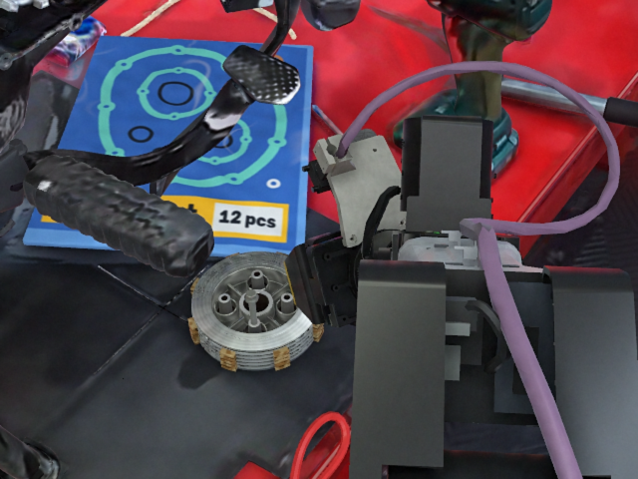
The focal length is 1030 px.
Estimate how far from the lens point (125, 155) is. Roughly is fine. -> 102 centimeters.
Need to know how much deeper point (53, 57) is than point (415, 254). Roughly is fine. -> 65 centimeters.
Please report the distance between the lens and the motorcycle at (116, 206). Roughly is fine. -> 55 centimeters.
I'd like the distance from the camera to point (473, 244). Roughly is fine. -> 49 centimeters.
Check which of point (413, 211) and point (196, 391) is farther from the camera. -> Point (196, 391).
